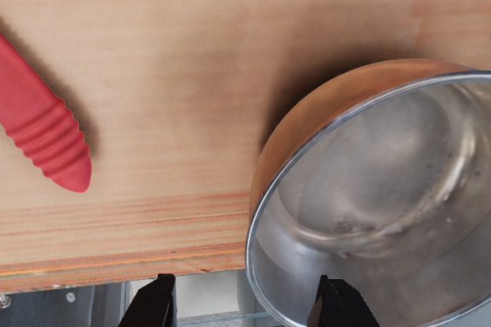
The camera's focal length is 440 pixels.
1. Fingertips to the surface at (403, 266): how far, in m? Digits only.
0.109
2. Fingertips to the surface at (158, 172): how far, in m? Digits only.
0.073
3. Fingertips to the surface at (453, 66): how far, in m? Digits only.
0.095
